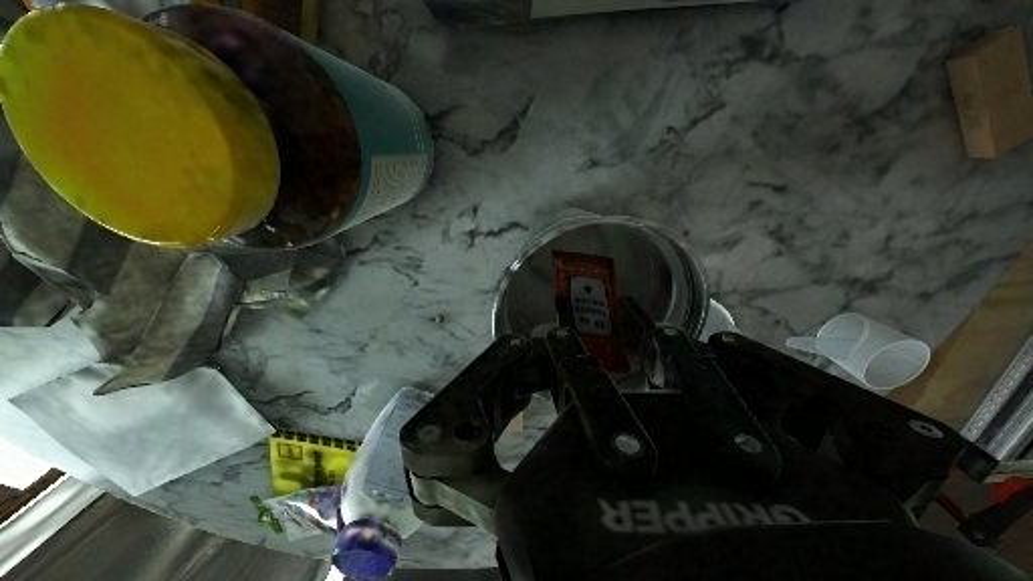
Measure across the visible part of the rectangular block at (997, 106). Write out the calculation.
True size ≈ 7.8 cm
Opposite edges: (981, 36), (1008, 151)
Apparent size = √((1008 - 981)² + (151 - 36)²) = 118 px
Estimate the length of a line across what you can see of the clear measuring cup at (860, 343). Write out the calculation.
True size ≈ 4.7 cm
Opposite edges: (848, 370), (873, 319)
Apparent size = √((873 - 848)² + (370 - 319)²) = 57 px
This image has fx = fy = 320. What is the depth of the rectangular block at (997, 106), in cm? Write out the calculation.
Distance = focal length · true size / apparent size = 320 · 7.8 / 118 = 21.2 cm
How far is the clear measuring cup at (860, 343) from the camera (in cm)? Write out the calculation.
Distance = focal length · true size / apparent size = 320 · 4.7 / 57 = 26.4 cm
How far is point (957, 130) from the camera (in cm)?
22.1
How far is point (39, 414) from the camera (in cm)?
31.7
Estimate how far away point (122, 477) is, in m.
0.349
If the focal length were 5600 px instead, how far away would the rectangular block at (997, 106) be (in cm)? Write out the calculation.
Distance = focal length · true size / apparent size = 5600 · 7.8 / 118 = 370.2 cm
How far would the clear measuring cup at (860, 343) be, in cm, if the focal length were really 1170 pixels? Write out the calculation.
Distance = focal length · true size / apparent size = 1170 · 4.7 / 57 = 96.5 cm
